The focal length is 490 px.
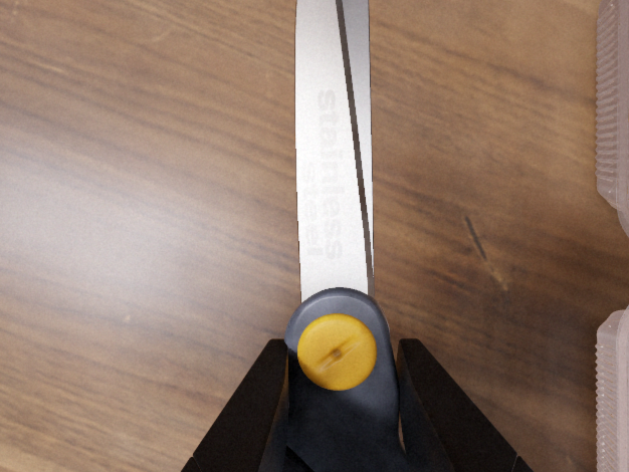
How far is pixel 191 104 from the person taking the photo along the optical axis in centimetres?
21.0

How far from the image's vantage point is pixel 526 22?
0.709 ft

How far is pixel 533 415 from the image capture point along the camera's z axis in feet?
0.737

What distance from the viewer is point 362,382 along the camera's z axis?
4.00 inches

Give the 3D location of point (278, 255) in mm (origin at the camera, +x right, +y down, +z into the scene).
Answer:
(-16, 8, 215)

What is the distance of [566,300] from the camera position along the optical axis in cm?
22.3

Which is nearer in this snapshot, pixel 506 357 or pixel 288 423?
pixel 288 423

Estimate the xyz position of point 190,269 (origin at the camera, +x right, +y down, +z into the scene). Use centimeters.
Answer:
(-5.4, 1.4, 21.3)

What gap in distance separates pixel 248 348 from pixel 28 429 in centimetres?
10.0

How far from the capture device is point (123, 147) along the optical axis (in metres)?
0.209

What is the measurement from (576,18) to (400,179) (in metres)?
0.105

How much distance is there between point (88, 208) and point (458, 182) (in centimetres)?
16.0

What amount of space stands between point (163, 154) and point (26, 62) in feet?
0.220

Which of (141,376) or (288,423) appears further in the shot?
(141,376)

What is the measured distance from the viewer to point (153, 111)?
209 millimetres

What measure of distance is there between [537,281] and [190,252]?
0.154m

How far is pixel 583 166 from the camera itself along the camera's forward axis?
8.68 inches

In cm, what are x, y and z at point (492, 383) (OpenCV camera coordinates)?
(8.0, 6.6, 22.3)

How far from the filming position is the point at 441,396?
8.8 centimetres

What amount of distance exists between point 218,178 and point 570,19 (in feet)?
0.556

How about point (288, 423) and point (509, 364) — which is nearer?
point (288, 423)
